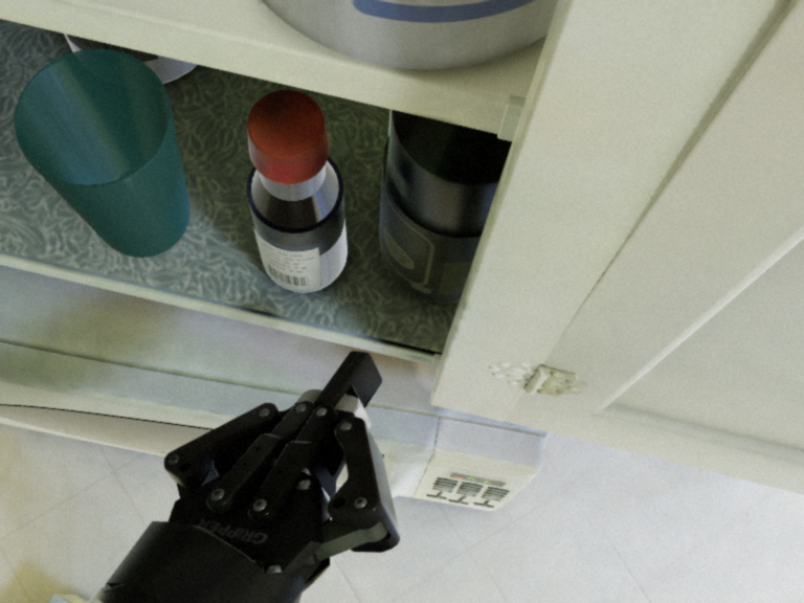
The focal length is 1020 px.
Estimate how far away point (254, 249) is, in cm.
60.1
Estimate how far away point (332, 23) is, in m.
0.290
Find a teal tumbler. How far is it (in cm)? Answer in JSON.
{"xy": [126, 171], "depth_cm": 60.4}
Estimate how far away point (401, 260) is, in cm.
55.6
